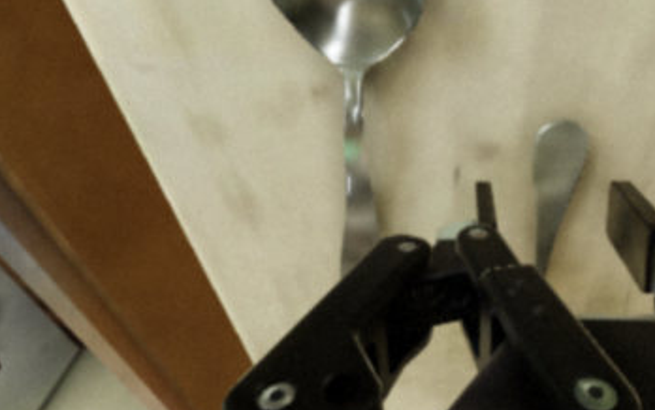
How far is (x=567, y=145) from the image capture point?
148 mm

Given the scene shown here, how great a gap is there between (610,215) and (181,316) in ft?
1.307

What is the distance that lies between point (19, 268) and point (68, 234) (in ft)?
0.092

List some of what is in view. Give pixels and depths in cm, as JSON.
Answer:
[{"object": "silver utensil", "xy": [563, 166], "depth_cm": 15.4}]

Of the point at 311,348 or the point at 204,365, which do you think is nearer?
the point at 311,348

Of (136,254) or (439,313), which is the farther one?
(136,254)

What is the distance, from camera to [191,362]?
494 millimetres

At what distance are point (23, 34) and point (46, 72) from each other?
23 millimetres

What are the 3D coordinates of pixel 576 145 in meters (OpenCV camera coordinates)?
(0.089, -0.021, 0.147)

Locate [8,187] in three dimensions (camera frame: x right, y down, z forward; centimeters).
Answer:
(-15.7, -1.5, 31.1)

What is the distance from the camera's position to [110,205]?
37.4 centimetres

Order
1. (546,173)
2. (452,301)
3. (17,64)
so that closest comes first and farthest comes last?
1. (452,301)
2. (546,173)
3. (17,64)

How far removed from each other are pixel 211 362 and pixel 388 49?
45.7 centimetres

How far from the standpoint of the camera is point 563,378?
0.215ft

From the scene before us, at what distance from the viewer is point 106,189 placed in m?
0.369

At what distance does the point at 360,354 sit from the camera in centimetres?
8.6

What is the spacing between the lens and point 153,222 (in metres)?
0.422

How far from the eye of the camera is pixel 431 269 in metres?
0.114
